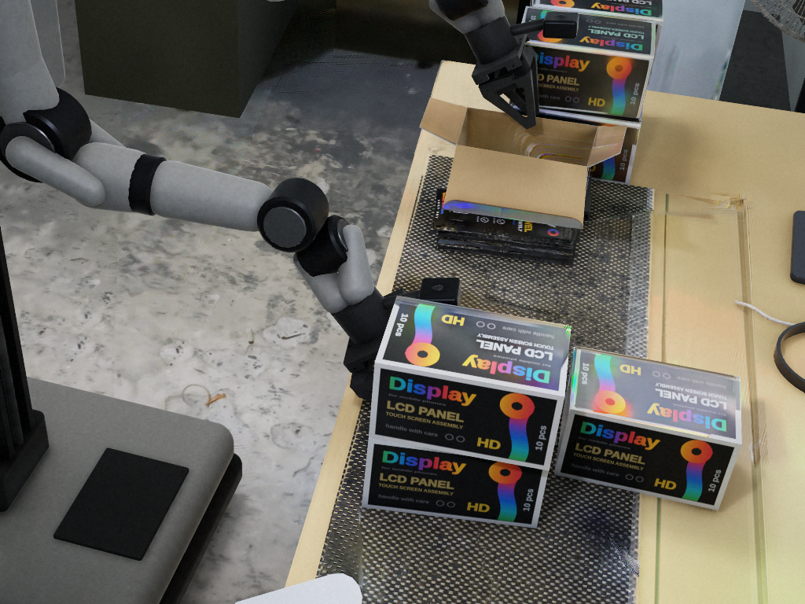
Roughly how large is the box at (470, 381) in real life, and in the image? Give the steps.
Physical size ≈ 18.0 cm
Edge pixels: (374, 364), (564, 399)
Size in pixels = √((564 - 374)² + (399 - 364)²) = 193 px
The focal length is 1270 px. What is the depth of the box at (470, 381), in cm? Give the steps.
Depth = focal length · physical size / size in pixels = 1270 · 18.0 / 193 = 118.4 cm
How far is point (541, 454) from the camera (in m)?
1.228
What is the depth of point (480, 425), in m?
1.218
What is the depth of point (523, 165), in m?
1.648
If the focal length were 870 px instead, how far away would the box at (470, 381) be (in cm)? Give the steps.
Depth = focal length · physical size / size in pixels = 870 · 18.0 / 193 = 81.1 cm
